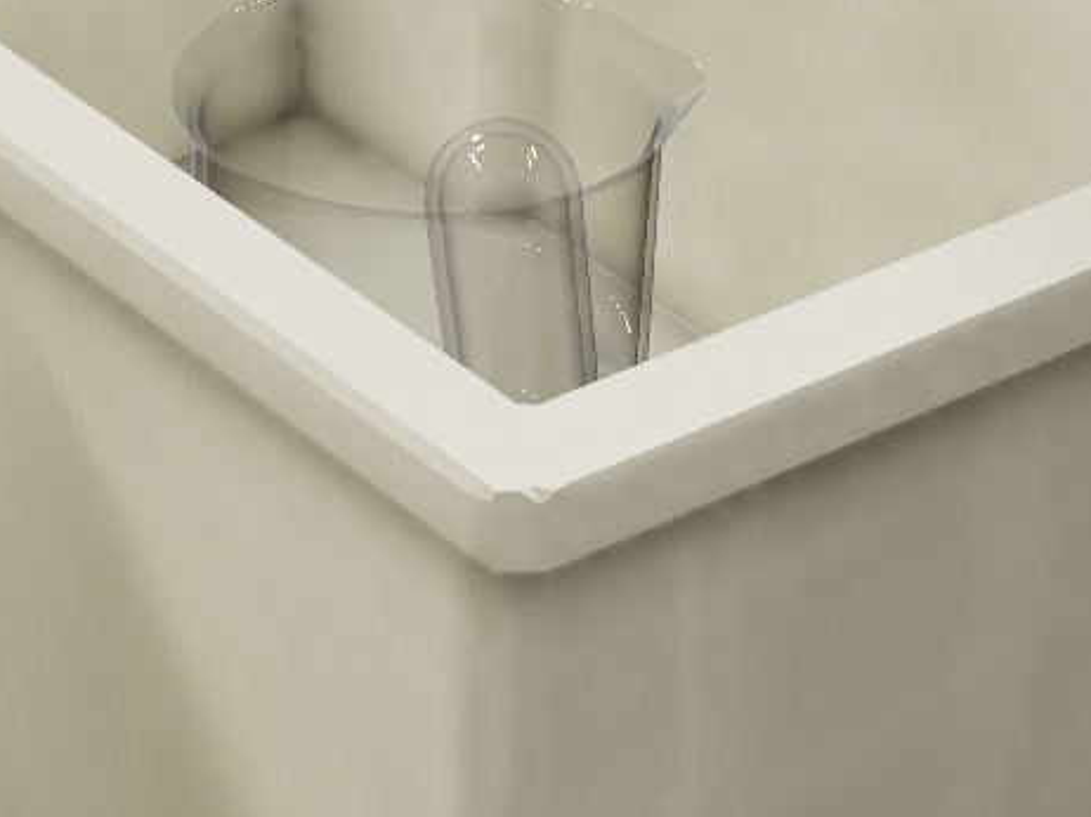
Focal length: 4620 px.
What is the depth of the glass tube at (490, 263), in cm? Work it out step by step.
Real size ≈ 1.1 cm
Endpoints: (432, 269), (587, 255)
Size in pixels = √((587 − 432)² + (269 − 255)²) = 156 px
Distance = focal length × real size ÷ size in pixels = 4620 × 1.1 ÷ 156 = 32.6 cm
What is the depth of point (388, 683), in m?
0.335
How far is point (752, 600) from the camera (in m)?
0.338
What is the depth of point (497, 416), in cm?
31.6
